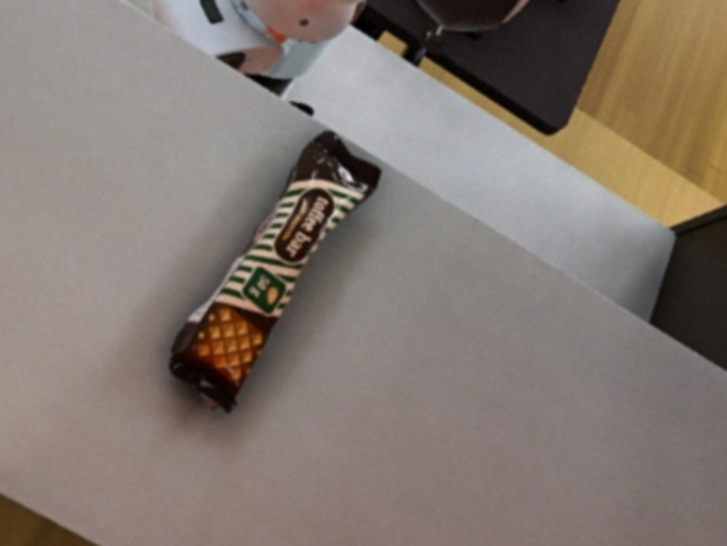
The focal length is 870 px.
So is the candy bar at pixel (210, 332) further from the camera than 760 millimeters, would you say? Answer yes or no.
No

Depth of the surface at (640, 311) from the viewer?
1084 millimeters

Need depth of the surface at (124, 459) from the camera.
358 millimeters

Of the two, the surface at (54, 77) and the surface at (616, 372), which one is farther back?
The surface at (616, 372)

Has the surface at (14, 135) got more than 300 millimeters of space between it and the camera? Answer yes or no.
Yes

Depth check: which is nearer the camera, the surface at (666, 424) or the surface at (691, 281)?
The surface at (666, 424)

